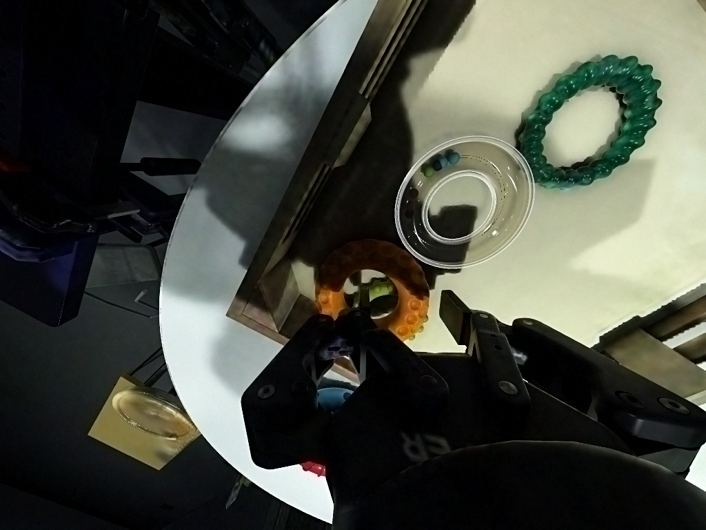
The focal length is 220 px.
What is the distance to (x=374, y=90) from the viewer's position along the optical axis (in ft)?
0.40

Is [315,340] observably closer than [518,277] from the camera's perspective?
Yes

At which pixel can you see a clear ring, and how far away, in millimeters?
(507,200), 132 millimeters

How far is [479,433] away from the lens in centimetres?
6.1

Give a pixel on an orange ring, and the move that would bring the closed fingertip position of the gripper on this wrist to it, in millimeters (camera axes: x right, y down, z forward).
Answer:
(401,260), offset (-6, -28, -17)

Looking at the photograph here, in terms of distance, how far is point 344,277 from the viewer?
0.16m

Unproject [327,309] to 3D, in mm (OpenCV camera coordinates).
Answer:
(-20, 35, 172)

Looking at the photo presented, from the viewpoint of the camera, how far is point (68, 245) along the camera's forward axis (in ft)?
0.65

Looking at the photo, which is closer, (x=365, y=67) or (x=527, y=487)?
(x=527, y=487)

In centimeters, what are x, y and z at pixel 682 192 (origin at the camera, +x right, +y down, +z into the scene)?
(20.8, -4.6, 13.9)

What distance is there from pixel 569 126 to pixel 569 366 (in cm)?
13.5

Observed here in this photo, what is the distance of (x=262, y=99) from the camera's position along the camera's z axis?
0.458ft

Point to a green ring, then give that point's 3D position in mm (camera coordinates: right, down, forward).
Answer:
[636,87], at (144, -91, 112)

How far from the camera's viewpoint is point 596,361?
0.08 metres

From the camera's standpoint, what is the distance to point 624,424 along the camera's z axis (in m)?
0.07

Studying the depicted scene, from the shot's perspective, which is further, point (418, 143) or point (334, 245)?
point (334, 245)

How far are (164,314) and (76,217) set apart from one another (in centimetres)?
11.0

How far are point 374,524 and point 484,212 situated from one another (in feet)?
0.56

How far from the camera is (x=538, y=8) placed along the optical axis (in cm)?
11.0

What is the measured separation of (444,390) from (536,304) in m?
0.17

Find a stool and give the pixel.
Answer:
(146, 416)
